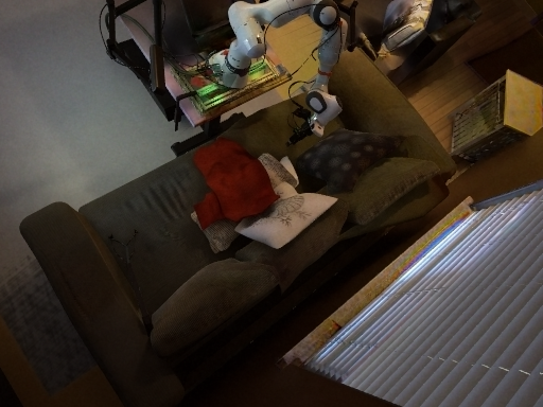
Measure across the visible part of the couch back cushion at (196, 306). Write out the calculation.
True size: about 52.5 cm
Edge pixels: (150, 338), (259, 263)
Size in the image = sqrt((259 - 150)^2 + (338 - 263)^2) = 132 px
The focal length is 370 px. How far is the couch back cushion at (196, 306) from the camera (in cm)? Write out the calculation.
Distance from the camera = focal length * true size / size in the image = 370 * 52.5 / 132 = 147.2 cm
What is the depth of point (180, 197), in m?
2.00
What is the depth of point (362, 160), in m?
1.99
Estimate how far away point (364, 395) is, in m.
0.88
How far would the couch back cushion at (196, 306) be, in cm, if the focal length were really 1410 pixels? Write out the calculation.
Distance from the camera = focal length * true size / size in the image = 1410 * 52.5 / 132 = 560.8 cm
